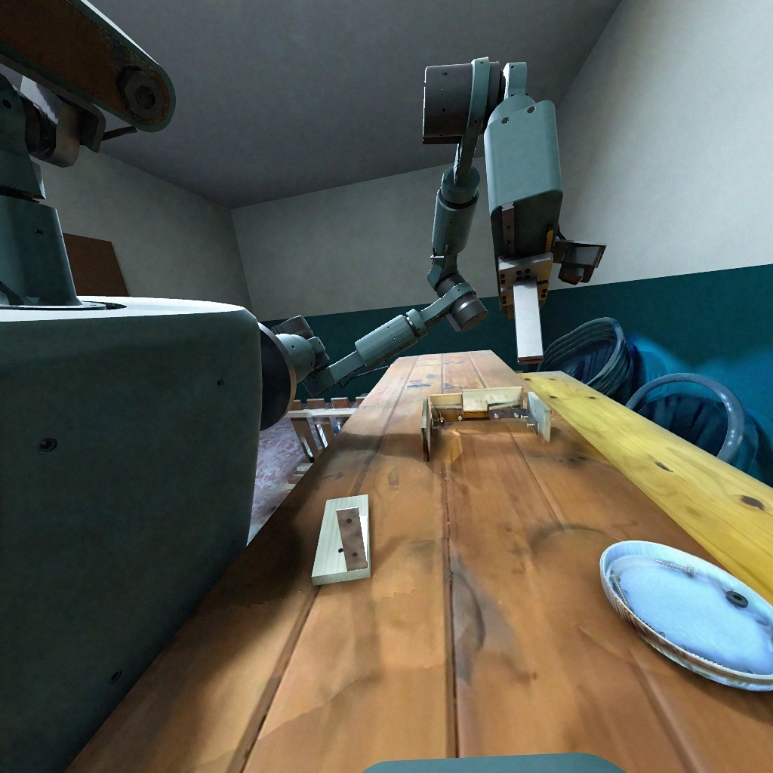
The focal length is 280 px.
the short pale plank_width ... 5.4 cm
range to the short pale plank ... 24.7 cm
